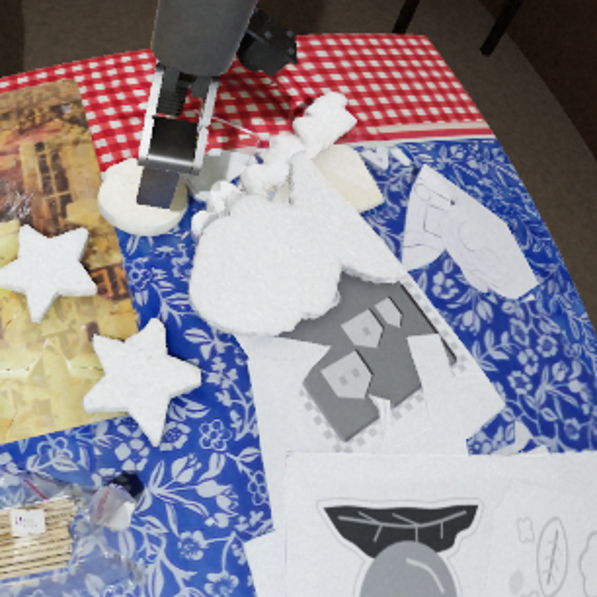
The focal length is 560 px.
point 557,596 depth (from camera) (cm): 36.6
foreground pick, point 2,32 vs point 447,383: point 447,383
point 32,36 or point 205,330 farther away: point 32,36
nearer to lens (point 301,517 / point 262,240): point 301,517
